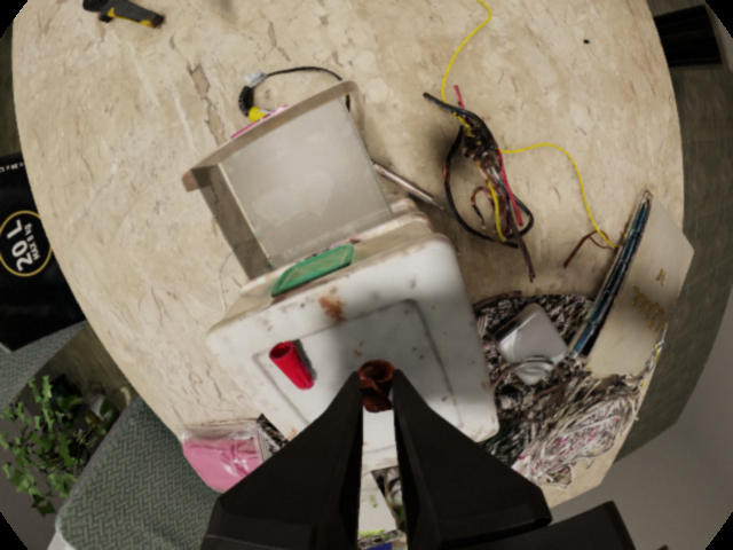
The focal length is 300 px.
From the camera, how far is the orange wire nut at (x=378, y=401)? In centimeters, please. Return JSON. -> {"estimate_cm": 10.1}
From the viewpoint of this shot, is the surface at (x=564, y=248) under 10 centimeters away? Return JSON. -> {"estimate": false}
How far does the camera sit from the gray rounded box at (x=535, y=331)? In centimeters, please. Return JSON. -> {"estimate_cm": 26.7}
